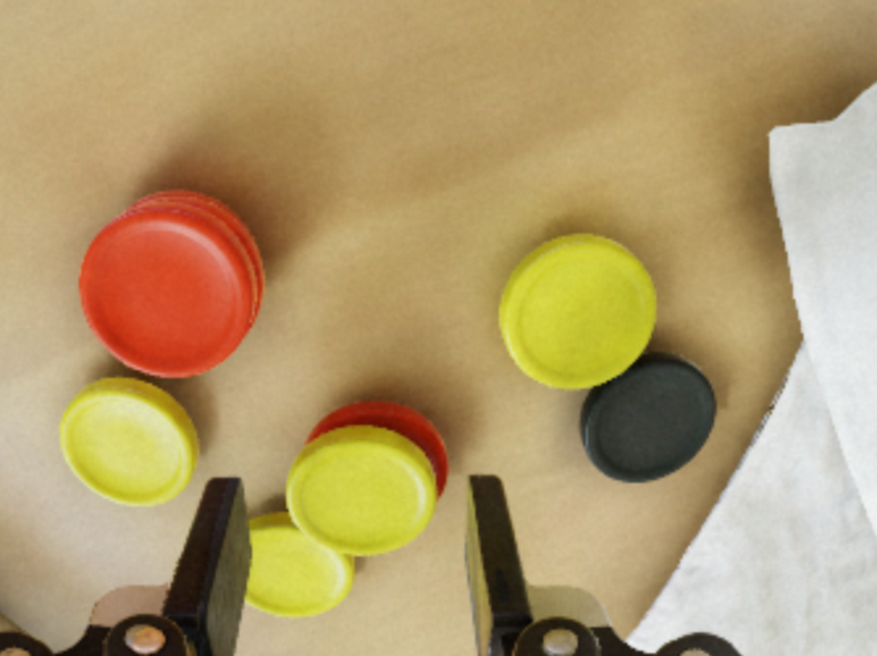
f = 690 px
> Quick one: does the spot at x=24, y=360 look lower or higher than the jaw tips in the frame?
In the frame, the spot at x=24, y=360 appears higher than the jaw tips.
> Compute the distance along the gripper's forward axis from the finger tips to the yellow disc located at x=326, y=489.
Something like 1 centimetre.
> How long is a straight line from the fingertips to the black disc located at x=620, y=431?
The black disc located at x=620, y=431 is 6 centimetres away.
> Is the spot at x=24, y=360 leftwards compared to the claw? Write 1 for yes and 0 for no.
1
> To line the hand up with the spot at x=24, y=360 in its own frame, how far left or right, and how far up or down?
It's 7 centimetres left and 2 centimetres up.
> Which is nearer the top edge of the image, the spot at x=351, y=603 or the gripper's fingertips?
The gripper's fingertips are nearer the top of the image than the spot at x=351, y=603.
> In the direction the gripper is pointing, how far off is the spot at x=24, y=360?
2 centimetres forward.
